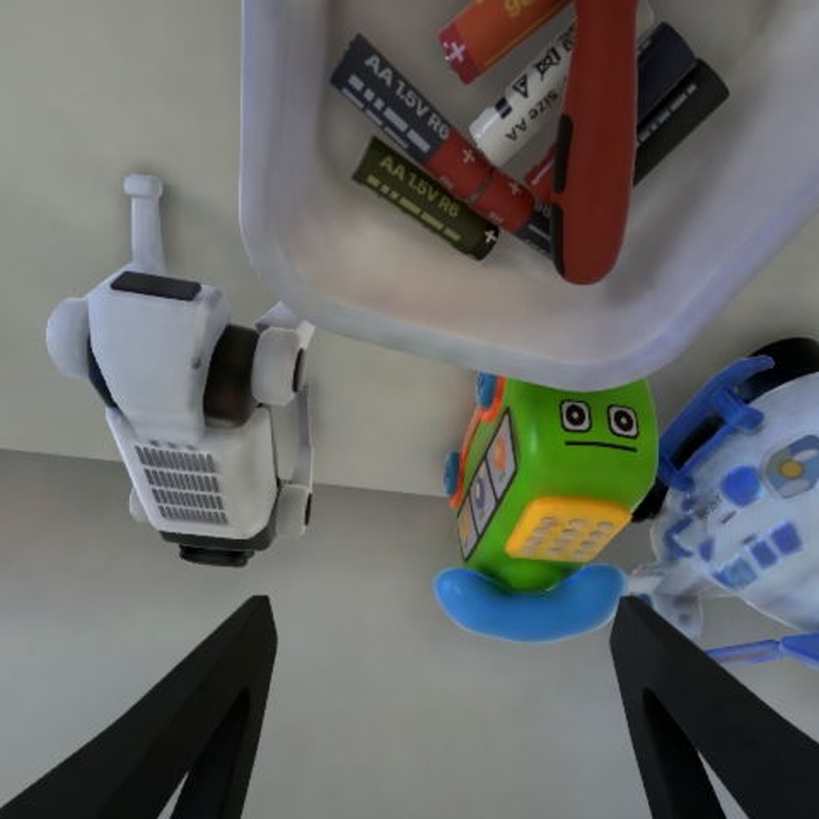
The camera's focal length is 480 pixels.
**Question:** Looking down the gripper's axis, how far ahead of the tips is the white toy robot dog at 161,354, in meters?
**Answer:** 0.044 meters

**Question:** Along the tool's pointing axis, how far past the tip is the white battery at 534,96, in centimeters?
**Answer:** 8.4 centimeters

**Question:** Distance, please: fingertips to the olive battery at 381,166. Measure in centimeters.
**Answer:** 12.1 centimeters

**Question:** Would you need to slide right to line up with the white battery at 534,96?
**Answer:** Yes

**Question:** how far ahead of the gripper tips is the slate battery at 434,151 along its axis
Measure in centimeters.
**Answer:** 8.8 centimeters

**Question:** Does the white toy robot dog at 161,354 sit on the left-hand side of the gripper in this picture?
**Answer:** Yes

